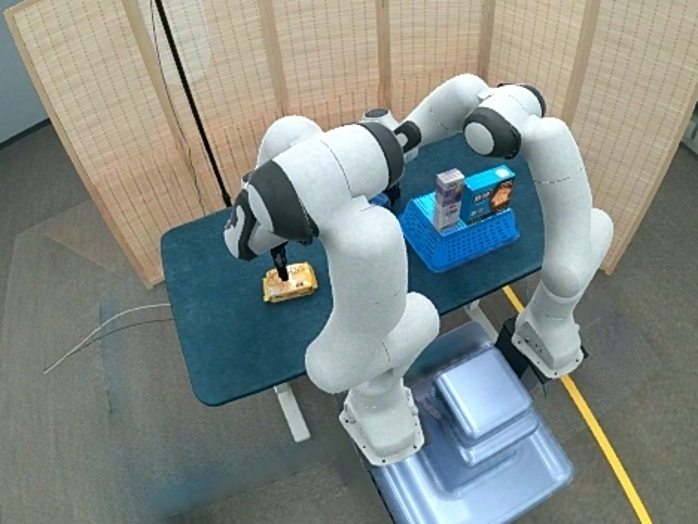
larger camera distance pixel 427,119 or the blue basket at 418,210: the blue basket at 418,210
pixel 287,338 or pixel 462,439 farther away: pixel 287,338
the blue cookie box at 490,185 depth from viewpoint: 1143 millimetres
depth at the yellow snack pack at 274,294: 1195 millimetres
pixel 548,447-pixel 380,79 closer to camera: pixel 548,447
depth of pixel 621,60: 1372 millimetres
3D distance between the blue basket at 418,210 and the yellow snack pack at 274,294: 497 millimetres
